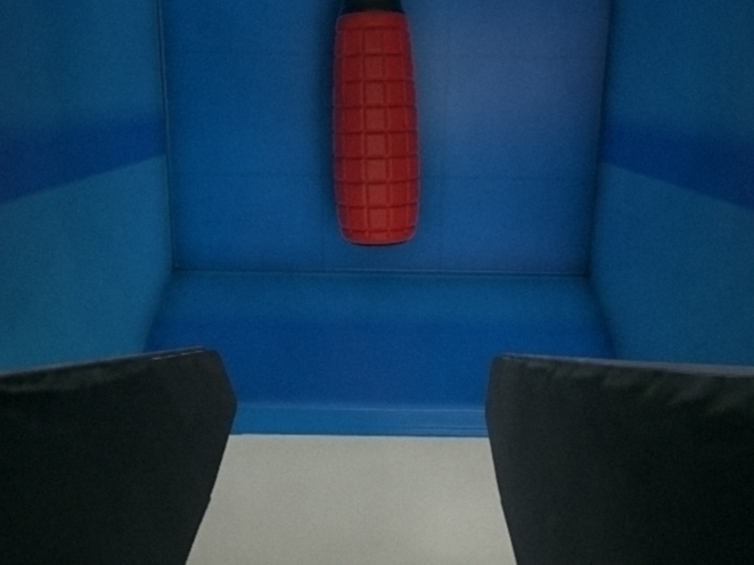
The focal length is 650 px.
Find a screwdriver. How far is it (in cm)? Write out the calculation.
Pixel: (385, 119)
Edge pixels: (334, 78), (414, 78)
Span in the image = 414 - 334 = 80 px
True span: about 2.0 cm
Distance = focal length * true span / span in the image = 650 * 2.0 / 80 = 16.2 cm
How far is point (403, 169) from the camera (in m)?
0.161
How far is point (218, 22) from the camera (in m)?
0.173
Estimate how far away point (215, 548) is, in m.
0.215
